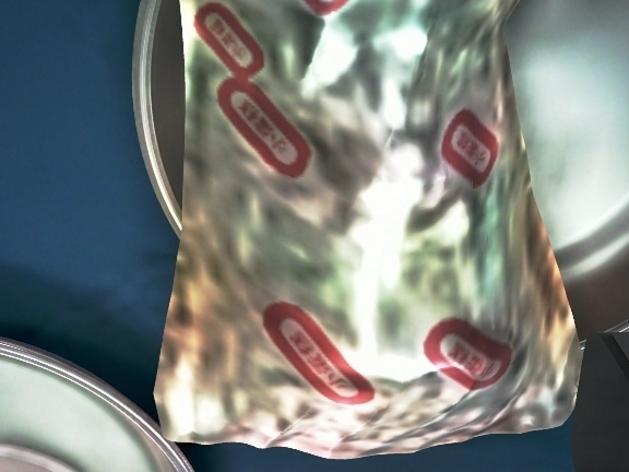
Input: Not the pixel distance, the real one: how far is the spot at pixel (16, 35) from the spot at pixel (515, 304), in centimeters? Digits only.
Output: 11.7
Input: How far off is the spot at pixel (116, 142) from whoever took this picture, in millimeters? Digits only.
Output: 203
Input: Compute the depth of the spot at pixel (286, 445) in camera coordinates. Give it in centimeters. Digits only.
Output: 20.4
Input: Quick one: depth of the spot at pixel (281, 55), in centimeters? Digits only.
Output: 15.6
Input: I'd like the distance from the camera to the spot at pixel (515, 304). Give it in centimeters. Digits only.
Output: 18.2
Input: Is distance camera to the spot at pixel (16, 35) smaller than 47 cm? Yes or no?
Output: yes
